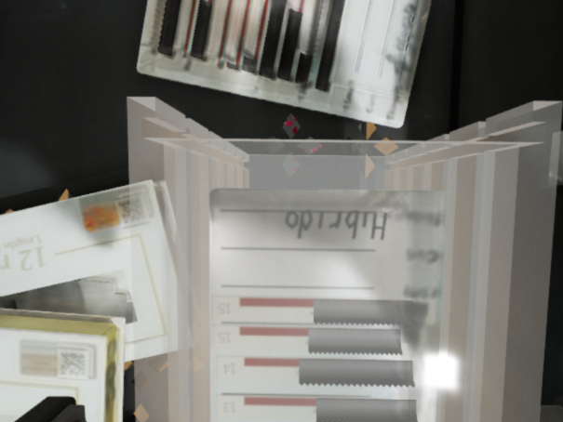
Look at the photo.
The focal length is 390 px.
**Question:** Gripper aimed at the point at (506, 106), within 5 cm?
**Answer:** nope

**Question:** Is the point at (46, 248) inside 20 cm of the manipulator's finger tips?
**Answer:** yep

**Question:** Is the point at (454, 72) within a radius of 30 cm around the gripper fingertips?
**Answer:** yep

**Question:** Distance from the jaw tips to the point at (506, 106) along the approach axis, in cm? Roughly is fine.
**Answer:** 4 cm

